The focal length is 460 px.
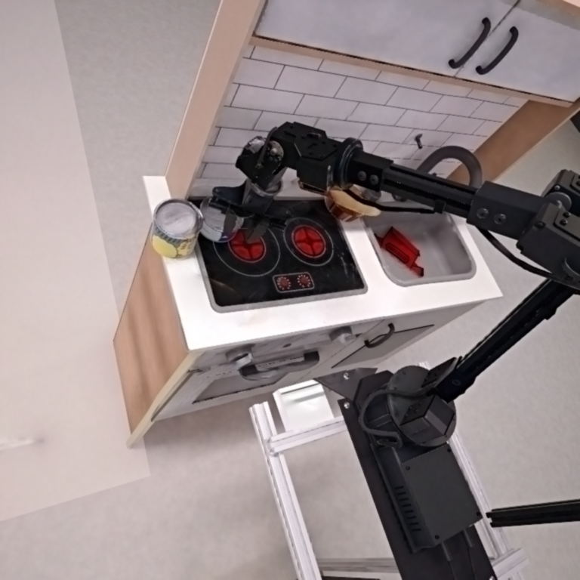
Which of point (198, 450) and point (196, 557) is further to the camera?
point (198, 450)

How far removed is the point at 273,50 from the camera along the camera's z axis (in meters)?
0.556

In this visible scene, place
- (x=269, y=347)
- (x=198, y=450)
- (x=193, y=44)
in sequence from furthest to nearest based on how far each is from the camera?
(x=193, y=44)
(x=198, y=450)
(x=269, y=347)

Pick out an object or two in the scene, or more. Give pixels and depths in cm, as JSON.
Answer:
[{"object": "gray stove knob", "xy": [233, 356], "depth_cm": 66.9}]

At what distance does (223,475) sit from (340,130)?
905mm

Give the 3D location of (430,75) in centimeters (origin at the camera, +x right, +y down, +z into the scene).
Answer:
(18.0, -27.5, 59.0)

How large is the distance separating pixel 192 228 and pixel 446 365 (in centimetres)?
37.1

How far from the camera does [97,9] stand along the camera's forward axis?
181.2 cm

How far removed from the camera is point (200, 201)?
27.70 inches

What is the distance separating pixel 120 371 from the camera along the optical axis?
3.884 feet

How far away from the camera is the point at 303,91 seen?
632 millimetres

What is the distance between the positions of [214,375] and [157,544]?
567 millimetres

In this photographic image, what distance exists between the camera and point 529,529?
1532mm

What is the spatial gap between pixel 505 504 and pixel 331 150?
155.4cm

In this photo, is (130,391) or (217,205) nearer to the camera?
(217,205)

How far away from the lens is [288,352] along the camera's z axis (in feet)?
2.594

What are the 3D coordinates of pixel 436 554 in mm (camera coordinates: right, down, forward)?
(183, 331, 578)

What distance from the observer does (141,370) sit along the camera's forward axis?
0.978 metres
